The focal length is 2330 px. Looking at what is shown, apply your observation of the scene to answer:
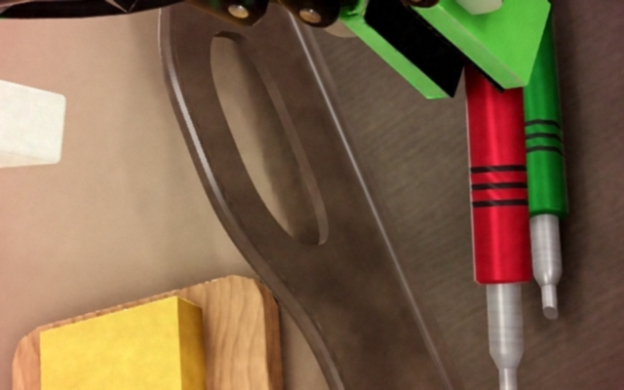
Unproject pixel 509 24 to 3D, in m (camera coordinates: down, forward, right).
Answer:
(-0.039, 0.530, 0.045)

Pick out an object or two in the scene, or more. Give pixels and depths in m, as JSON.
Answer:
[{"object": "red screwdriver", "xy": [501, 257], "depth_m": 0.541}]

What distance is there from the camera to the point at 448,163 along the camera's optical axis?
68.0 centimetres

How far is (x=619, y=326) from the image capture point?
63.7 centimetres

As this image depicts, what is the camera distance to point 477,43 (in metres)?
0.52

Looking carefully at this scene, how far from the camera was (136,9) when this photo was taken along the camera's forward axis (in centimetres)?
47.2

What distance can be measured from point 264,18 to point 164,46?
0.04m

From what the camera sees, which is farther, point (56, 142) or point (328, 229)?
point (328, 229)

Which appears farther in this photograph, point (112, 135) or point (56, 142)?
point (112, 135)

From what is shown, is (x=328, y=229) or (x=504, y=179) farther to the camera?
(x=328, y=229)

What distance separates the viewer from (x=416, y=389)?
651mm

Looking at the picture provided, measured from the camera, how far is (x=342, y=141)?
2.296 feet

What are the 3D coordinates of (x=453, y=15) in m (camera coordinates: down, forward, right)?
(-0.040, 0.516, 0.031)

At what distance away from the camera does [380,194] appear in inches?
27.12

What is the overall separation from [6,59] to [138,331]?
5.40 inches

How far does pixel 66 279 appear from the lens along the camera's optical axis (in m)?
0.74

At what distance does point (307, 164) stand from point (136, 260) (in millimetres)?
76

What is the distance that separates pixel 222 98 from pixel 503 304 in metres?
0.21
